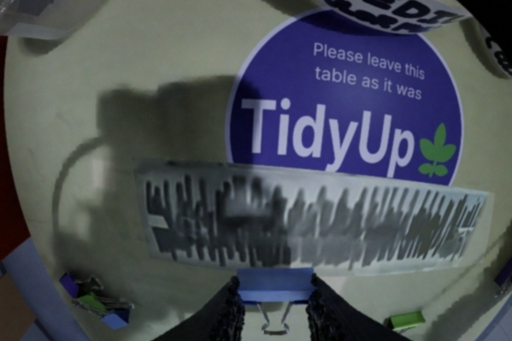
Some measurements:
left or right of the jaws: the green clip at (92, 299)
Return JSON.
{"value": "left"}
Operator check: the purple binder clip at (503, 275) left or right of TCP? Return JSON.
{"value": "right"}
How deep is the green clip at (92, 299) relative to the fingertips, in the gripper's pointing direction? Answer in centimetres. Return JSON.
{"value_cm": 1.4}
